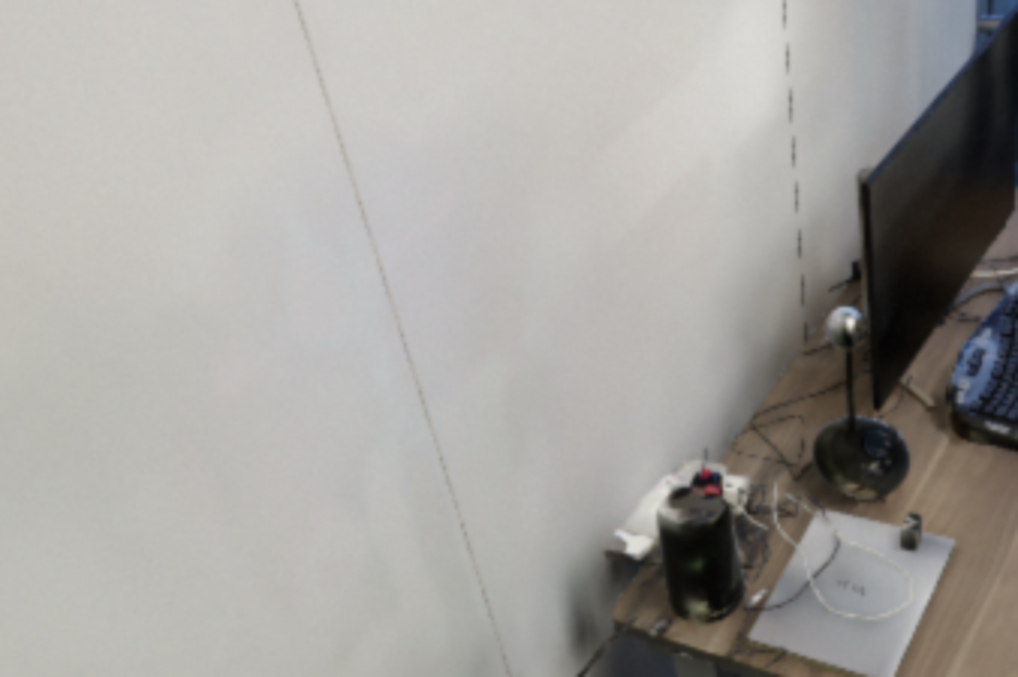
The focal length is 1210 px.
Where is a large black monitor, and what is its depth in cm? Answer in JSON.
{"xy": [938, 248], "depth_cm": 209.4}
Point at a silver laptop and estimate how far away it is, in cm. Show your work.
Position in the image: (808, 627)
Opposite edges: (789, 563), (917, 623)
Apparent span = √((917 - 789)² + (623 - 563)²) = 141 px
True span ≈ 21.8 cm
Depth = focal length × true span / apparent span = 1210 × 21.8 / 141 = 187.1 cm
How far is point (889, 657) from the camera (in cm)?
171.2
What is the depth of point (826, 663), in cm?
172.4
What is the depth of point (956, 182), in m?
2.099
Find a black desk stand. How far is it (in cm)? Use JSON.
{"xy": [874, 473], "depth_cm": 193.1}
